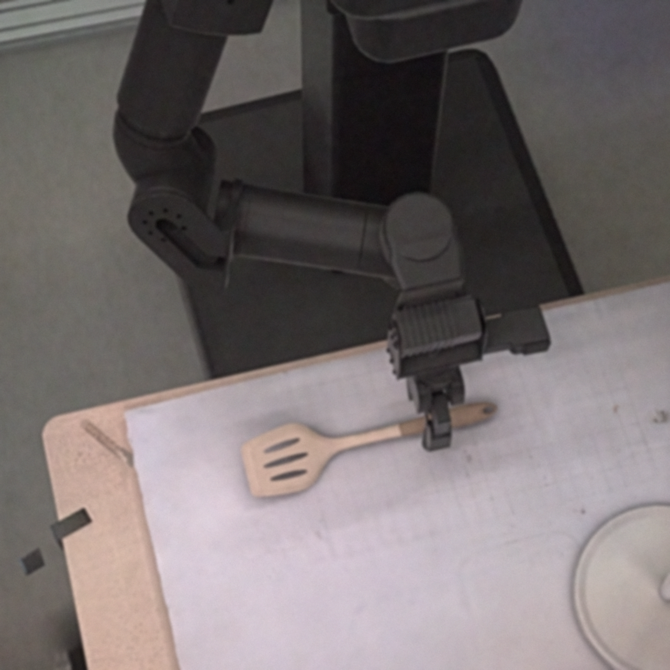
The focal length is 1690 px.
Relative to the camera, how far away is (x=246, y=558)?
6.363 feet

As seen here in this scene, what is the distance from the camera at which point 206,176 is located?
171.8 cm

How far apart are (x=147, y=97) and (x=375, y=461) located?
573mm

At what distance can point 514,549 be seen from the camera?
1.945m

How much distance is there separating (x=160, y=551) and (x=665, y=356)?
0.650 m

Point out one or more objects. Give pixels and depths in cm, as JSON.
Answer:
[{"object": "slotted spatula", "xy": [258, 480], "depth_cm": 194.3}]

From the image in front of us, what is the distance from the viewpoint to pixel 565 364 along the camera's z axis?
6.705 ft

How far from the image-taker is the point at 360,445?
1992mm

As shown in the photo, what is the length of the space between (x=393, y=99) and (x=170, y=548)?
0.625 meters

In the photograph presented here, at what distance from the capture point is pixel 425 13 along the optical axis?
166.8 cm

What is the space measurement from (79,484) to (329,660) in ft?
1.197

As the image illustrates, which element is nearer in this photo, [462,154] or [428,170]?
[428,170]

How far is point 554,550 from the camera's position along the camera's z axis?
1.945m

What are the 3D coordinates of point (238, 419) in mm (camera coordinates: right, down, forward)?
(-114, 100, 2012)

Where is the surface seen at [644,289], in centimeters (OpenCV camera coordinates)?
(38.2, -5.6, 208.8)

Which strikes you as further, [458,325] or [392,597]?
[392,597]

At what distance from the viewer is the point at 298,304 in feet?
8.179

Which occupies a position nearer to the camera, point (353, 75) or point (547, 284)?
point (353, 75)
